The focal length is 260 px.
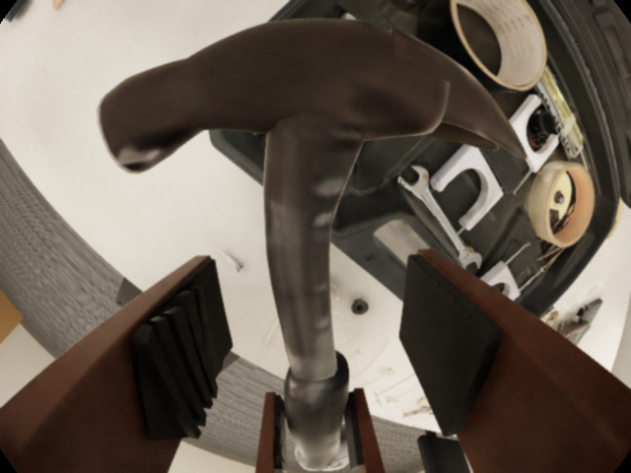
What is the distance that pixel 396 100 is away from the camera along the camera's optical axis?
5.0 centimetres

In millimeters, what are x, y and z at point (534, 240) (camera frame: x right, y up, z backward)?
(227, -5, -205)

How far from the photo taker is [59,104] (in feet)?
0.494

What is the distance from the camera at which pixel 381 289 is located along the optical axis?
0.791 ft

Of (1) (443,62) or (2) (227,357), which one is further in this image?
(2) (227,357)

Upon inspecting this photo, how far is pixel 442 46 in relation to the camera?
122 millimetres

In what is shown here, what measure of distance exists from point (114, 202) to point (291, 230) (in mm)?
233

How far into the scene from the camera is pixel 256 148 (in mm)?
154

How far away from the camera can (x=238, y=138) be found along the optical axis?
0.477 feet

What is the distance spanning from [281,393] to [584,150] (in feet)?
6.074

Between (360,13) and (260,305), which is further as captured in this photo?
(260,305)

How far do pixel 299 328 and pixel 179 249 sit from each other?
0.625ft

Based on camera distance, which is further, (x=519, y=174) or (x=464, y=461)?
(x=464, y=461)

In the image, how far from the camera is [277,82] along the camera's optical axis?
0.047 metres

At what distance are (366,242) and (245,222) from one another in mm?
102

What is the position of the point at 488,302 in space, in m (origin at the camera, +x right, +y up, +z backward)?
(0.027, -0.010, -0.034)

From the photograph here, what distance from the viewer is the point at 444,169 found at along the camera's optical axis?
0.179 meters
